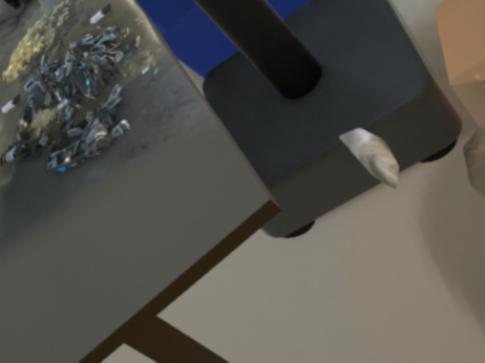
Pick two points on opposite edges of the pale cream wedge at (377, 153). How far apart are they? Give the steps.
Actual size ≈ 5.8 cm
Opposite edges: (363, 165), (387, 145)
Size in the image = √((387 - 363)² + (165 - 145)²) = 31 px
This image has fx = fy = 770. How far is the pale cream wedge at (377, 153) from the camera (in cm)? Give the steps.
Distance = focal length · actual size / size in the image = 770 · 5.8 / 31 = 144.1 cm
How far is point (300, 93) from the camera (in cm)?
201.9
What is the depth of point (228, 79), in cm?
227.6
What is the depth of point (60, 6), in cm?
179.0
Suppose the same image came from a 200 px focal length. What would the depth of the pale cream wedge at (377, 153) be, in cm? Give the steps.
Distance = focal length · actual size / size in the image = 200 · 5.8 / 31 = 37.4 cm
